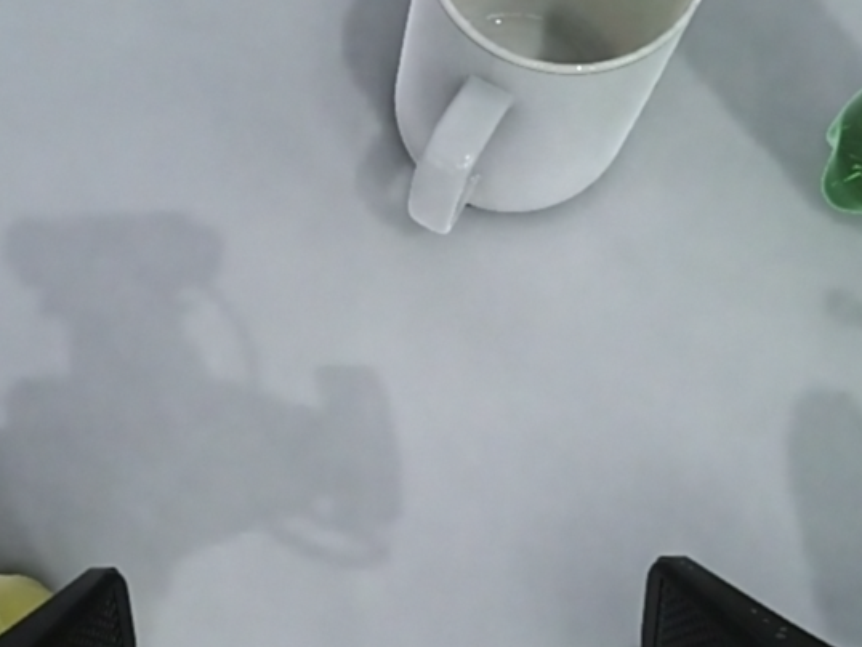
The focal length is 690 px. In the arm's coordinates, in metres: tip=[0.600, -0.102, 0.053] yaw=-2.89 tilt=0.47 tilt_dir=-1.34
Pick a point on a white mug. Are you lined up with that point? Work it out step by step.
White mug: at (521, 16)
Going straight down, the gripper lands at: (376, 546)
Offset right in the picture ≈ 0.067 m
Offset up in the picture ≈ 0.213 m
Picture right, in the arm's axes = (cos(yaw), sin(yaw)) = (cos(-2.89), sin(-2.89)) = (-0.969, -0.249)
Picture up, in the arm's axes = (-sin(yaw), cos(yaw)) = (0.249, -0.969)
Move = offset right × picture right + offset up × picture up = 0.067 × (-0.969, -0.249) + 0.213 × (0.249, -0.969) = (-0.012, -0.223) m
Goal = tip + move = (0.600, -0.102) + (-0.012, -0.223) = (0.588, -0.325) m
Length of the move = √((-0.012)² + (-0.223)²) = 0.223 m
Lined up (within 0.02 m)? 0.223 ≥ 0.02, so no
